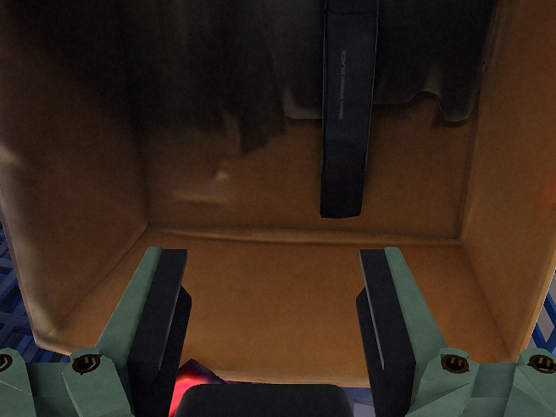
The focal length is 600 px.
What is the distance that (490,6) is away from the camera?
0.44 m

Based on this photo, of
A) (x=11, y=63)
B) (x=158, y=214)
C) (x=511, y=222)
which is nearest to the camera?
(x=11, y=63)

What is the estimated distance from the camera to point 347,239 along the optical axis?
0.55 m

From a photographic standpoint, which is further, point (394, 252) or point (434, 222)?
point (434, 222)

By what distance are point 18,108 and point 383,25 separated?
0.27 m

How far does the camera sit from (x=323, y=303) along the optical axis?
1.541 feet

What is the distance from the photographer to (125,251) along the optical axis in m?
0.53

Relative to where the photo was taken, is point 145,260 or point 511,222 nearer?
point 145,260

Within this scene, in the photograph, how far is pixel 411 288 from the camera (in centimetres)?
16.4

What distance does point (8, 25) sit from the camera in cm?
35.1

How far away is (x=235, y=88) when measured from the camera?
1.669ft

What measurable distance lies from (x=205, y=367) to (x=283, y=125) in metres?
0.22

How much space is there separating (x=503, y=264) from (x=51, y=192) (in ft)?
1.03

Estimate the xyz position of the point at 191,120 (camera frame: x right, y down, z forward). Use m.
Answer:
(-0.076, -0.077, 0.526)

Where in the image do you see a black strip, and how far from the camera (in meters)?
(358, 60), 0.457 meters

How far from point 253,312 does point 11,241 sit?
0.18 meters

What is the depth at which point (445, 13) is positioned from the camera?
0.45 metres

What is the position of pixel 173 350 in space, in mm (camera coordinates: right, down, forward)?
(-29, 40, 168)
